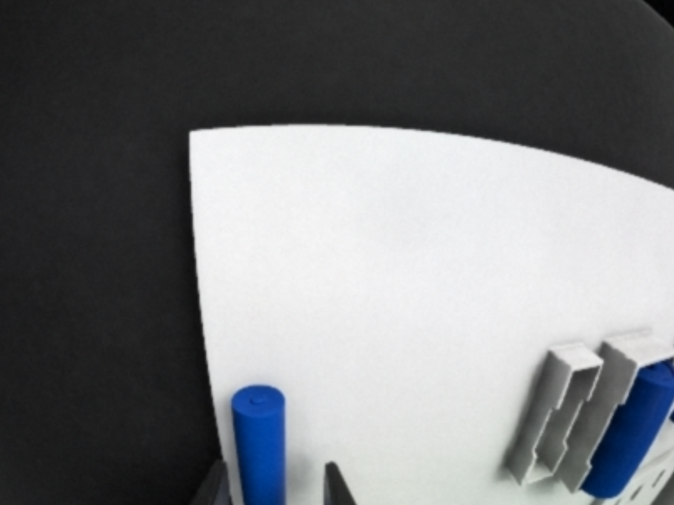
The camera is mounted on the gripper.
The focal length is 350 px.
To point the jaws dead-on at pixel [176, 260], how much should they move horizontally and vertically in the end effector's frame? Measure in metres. 0.027 m left, 0.059 m up
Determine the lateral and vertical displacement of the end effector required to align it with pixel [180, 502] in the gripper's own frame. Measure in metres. 0.042 m left, 0.042 m down
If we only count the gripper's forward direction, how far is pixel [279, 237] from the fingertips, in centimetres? approx. 0.6 cm
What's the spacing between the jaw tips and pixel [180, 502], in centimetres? approx. 6.6 cm
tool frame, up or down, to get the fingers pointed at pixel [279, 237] up
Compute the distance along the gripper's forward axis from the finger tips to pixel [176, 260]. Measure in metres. approx. 0.013 m
